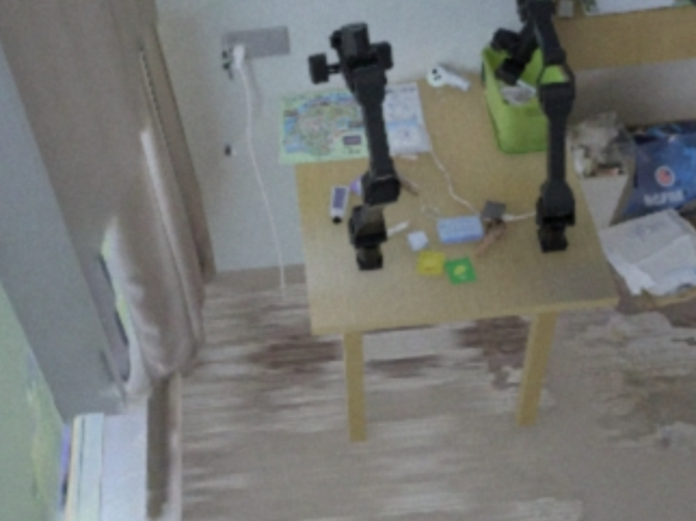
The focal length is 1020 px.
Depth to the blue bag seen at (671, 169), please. about 360 centimeters
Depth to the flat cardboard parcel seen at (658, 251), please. about 352 centimeters
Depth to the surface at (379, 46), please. about 230 centimeters
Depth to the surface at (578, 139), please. about 350 centimeters
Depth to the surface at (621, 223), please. about 362 centimeters
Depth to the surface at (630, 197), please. about 366 centimeters
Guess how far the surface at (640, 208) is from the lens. about 364 centimeters
